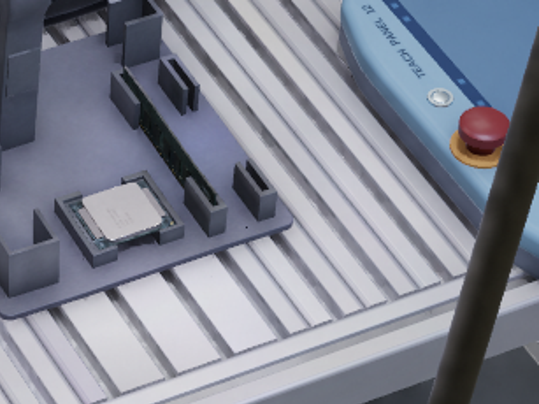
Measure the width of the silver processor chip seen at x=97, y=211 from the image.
0.05 m
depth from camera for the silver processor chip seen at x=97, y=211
2.06 m
